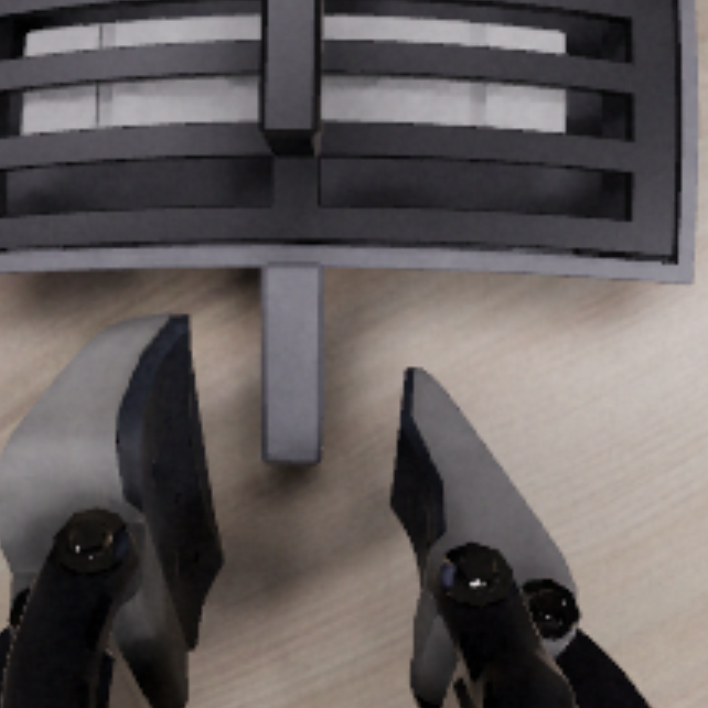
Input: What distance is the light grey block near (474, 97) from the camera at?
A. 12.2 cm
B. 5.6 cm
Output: A
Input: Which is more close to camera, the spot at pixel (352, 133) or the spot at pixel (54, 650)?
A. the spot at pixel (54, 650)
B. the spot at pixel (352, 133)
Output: A
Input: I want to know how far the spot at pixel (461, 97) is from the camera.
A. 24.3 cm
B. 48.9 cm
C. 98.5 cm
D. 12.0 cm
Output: D
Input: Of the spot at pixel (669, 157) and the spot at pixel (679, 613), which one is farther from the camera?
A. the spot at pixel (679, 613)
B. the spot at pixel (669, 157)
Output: A
